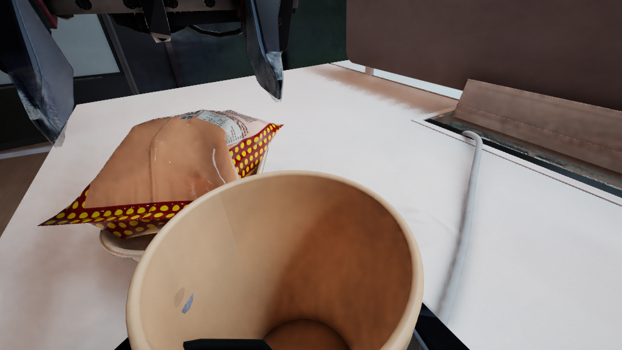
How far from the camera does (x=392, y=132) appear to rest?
43.9 cm

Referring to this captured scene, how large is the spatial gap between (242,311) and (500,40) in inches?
21.62

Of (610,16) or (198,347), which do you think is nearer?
(198,347)

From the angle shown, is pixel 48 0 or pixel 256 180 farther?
pixel 48 0

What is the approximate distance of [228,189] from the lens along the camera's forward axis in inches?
3.99

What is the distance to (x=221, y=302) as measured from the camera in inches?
4.34

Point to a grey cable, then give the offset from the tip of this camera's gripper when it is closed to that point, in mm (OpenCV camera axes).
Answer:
(459, 258), offset (126, 24, 114)

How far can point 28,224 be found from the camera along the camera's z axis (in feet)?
0.942

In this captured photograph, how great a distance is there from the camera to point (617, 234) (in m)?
0.241

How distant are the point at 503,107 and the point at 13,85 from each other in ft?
5.940

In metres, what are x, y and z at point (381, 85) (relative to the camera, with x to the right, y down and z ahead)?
(0.171, -0.216, 0.662)

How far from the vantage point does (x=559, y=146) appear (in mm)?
380

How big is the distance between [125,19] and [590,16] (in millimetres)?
518

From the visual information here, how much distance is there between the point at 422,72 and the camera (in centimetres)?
59.8

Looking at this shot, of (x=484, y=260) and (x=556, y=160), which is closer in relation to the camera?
(x=484, y=260)

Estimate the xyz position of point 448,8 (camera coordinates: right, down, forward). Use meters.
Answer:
(0.255, -0.308, 0.505)

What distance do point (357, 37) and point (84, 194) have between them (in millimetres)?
735

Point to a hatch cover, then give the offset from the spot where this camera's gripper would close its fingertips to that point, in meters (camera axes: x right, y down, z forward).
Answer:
(505, 111), offset (0.318, -0.144, 0.332)

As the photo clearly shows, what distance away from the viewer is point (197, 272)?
0.096 metres
